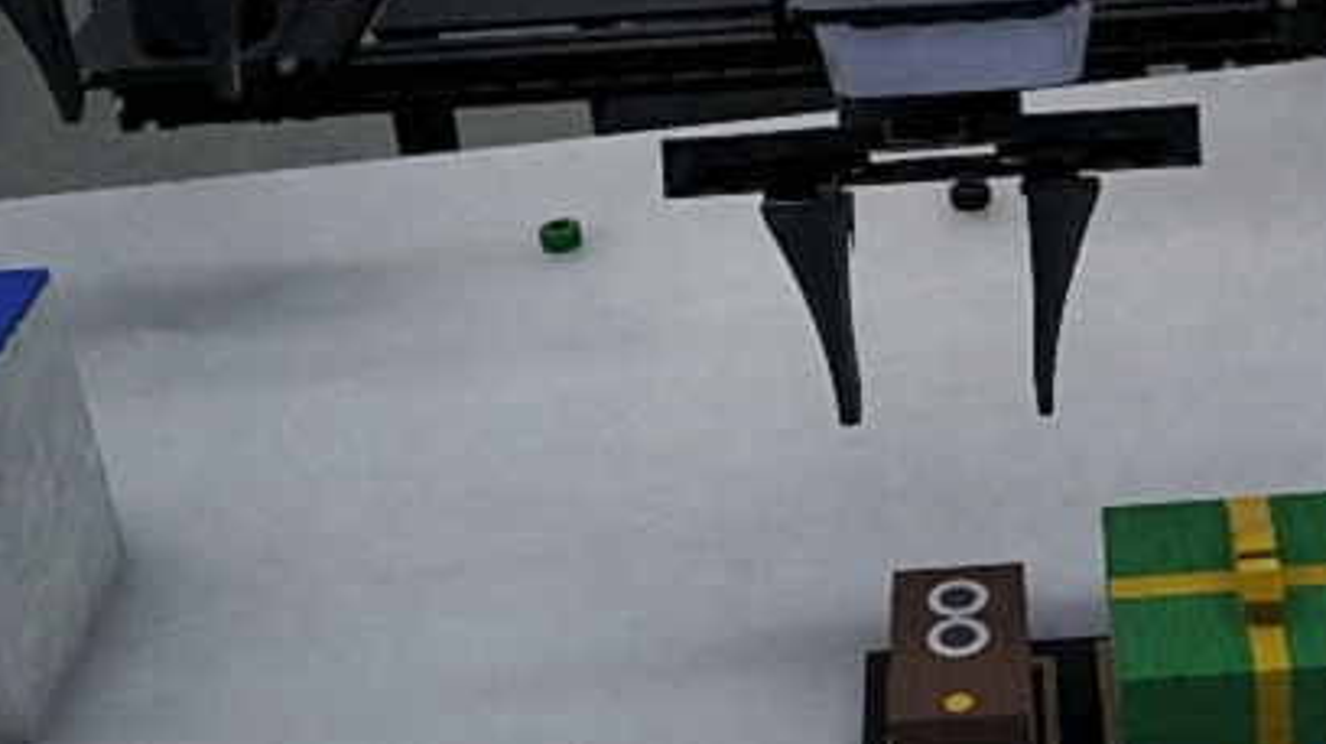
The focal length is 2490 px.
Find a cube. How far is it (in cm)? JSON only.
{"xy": [1213, 583], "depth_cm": 75.6}
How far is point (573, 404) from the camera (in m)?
1.005
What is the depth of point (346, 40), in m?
1.353
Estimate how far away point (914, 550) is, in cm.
89.9
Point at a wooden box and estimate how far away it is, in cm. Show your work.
Pixel: (973, 690)
Endpoints: (887, 699), (1033, 692)
Apparent size = sqrt((1033 - 887)**2 + (699 - 692)**2) = 146 px
Actual size ~ 4.3 cm
Depth = focal length * actual size / apparent size = 2490 * 4.3 / 146 = 73.3 cm
